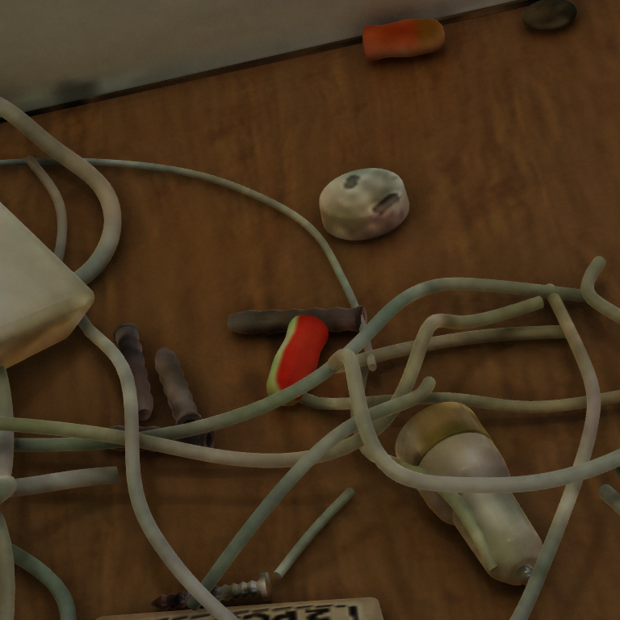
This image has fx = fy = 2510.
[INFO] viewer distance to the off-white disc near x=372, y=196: 72.6 centimeters
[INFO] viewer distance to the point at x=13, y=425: 63.9 centimeters
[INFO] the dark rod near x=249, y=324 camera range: 69.6 centimeters
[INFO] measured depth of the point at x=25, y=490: 63.4 centimeters
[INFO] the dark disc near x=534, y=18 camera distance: 79.9 centimeters
